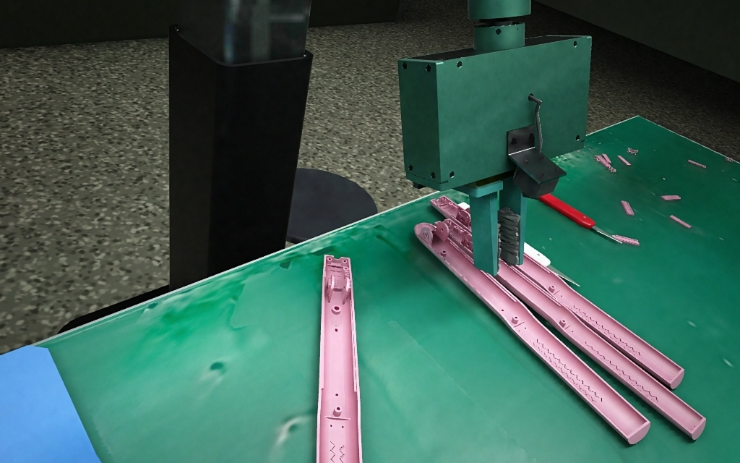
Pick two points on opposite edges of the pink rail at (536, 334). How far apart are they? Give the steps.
True size ≈ 25.7 cm
Opposite edges: (421, 222), (643, 437)
Apparent size = √((643 - 421)² + (437 - 222)²) = 309 px
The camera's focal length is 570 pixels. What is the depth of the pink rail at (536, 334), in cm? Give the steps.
Distance from the camera = focal length × true size / apparent size = 570 × 25.7 / 309 = 47.4 cm
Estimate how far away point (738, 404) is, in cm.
47.6
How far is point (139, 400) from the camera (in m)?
0.366
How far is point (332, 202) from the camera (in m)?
1.331
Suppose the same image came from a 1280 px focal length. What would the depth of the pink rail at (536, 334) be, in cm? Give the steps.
Distance from the camera = focal length × true size / apparent size = 1280 × 25.7 / 309 = 106.5 cm
